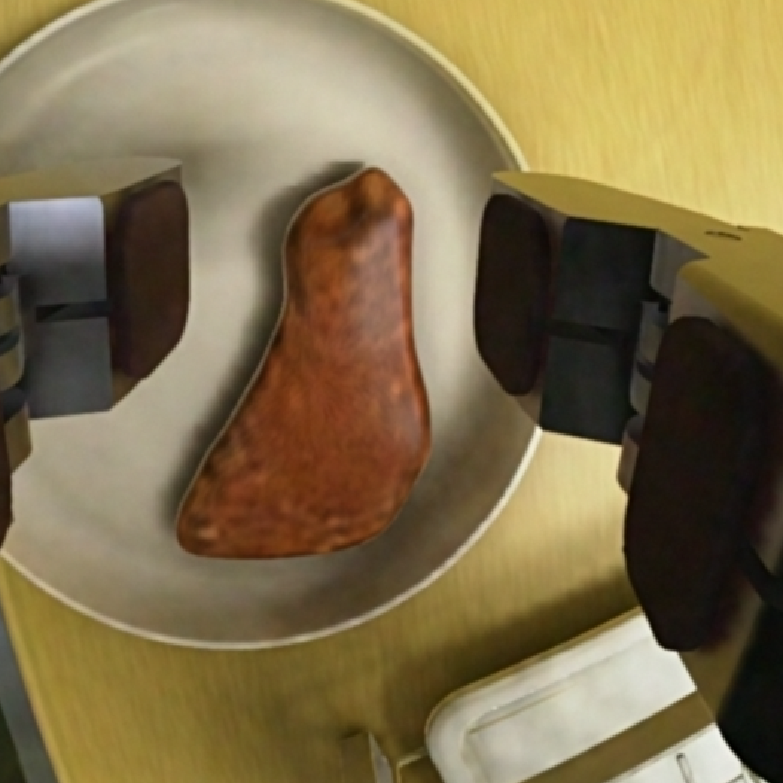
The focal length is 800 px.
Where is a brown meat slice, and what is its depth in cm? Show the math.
Location: (295, 469)
Opposite edges: (274, 559), (412, 205)
Size in pixels = √((412 - 274)² + (559 - 205)²) = 380 px
Physical size ≈ 12.4 cm
Distance = focal length × physical size / size in pixels = 800 × 12.4 / 380 = 26.1 cm
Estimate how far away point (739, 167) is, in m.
0.263
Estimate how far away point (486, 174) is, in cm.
24.9
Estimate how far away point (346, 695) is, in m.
0.285
